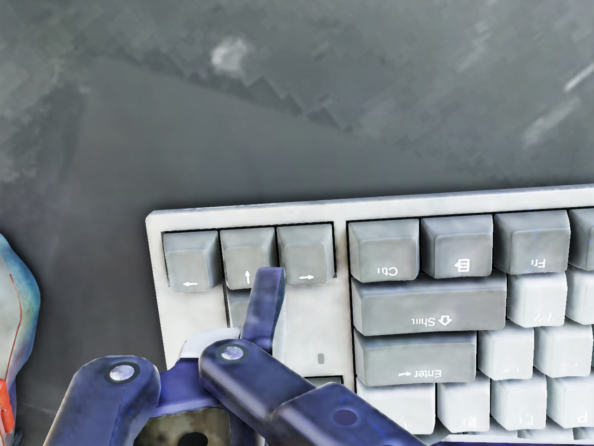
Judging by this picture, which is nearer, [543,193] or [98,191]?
[543,193]

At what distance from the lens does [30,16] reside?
20.4 cm

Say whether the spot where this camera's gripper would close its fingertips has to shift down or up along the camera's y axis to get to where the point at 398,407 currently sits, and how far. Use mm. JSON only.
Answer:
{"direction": "down", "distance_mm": 48}

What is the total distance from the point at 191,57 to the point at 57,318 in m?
0.115

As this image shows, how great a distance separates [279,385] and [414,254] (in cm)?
10.5

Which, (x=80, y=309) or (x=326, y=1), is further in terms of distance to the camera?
(x=80, y=309)

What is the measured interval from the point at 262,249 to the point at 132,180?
0.058m

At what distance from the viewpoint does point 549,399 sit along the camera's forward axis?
0.724 feet

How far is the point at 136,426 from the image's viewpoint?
0.098 m

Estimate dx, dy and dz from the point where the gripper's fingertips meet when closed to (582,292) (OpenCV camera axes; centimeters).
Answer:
(5.1, 0.7, 3.4)

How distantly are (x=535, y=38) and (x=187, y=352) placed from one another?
15.1 cm

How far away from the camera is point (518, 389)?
21.3 cm

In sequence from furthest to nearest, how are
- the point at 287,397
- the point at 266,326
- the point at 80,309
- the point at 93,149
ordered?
the point at 80,309 → the point at 93,149 → the point at 266,326 → the point at 287,397

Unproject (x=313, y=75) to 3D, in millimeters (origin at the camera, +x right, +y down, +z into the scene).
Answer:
(5, -49, 208)

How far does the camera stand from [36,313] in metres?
0.239

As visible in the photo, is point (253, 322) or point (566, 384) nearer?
point (253, 322)

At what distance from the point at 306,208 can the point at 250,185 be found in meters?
0.027

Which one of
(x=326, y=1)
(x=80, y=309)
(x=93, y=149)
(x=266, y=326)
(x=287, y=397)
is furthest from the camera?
(x=80, y=309)

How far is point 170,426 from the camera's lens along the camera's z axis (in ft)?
0.350

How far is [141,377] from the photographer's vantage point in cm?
10.5

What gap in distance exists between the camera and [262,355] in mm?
111

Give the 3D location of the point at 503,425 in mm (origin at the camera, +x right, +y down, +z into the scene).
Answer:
(71, 70, 217)

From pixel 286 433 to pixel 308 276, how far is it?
0.372ft

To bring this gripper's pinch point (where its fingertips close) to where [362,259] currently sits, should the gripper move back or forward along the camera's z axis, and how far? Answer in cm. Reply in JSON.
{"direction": "forward", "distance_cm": 3.2}

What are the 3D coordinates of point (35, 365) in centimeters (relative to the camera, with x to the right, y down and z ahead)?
(-10.5, 5.7, 25.2)

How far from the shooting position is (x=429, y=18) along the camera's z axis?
0.200 m

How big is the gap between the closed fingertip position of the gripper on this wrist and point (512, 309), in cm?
5.4
